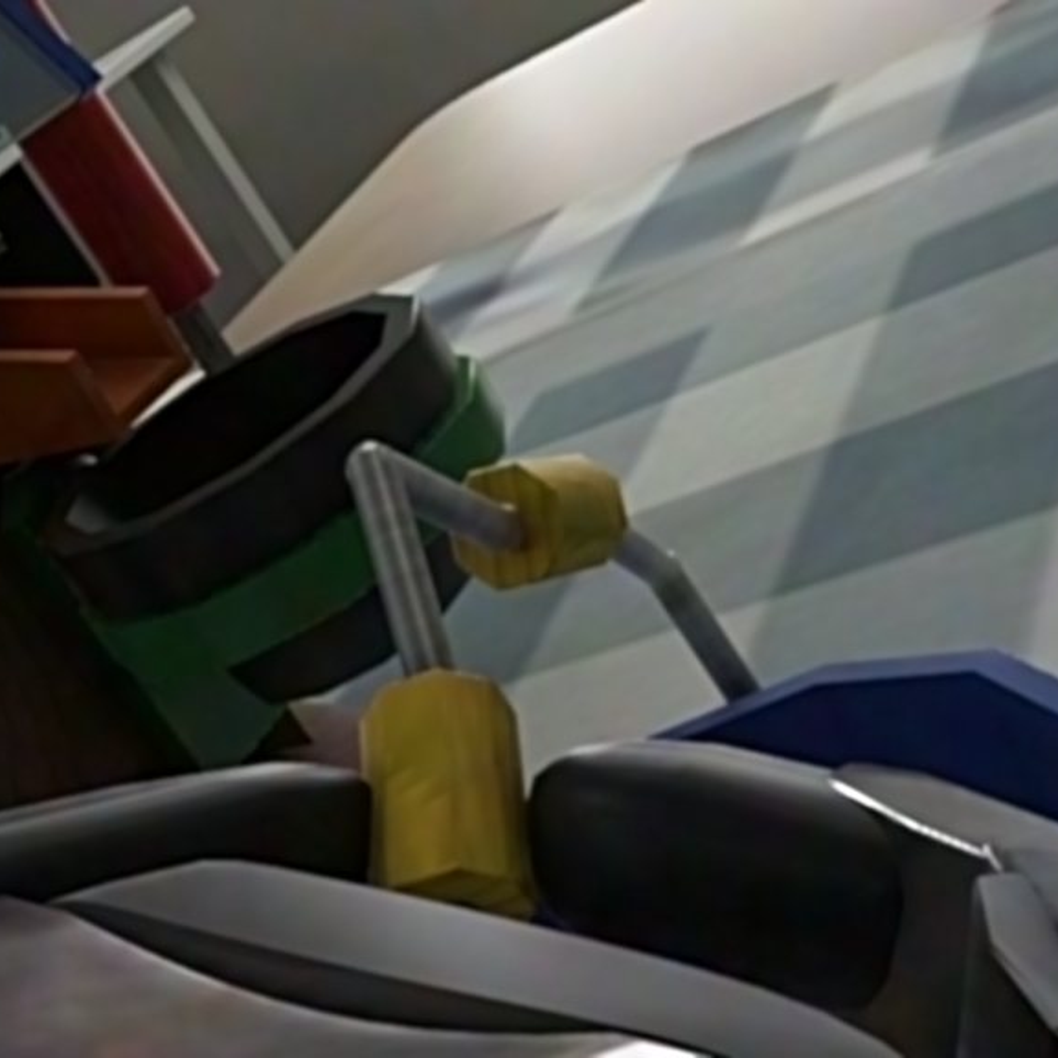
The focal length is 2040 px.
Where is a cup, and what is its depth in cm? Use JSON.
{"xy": [283, 460], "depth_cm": 26.9}
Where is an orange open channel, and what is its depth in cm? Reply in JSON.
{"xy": [120, 368], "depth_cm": 31.1}
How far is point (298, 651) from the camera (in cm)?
28.8
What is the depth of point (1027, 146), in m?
0.479
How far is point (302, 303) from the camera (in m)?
0.793
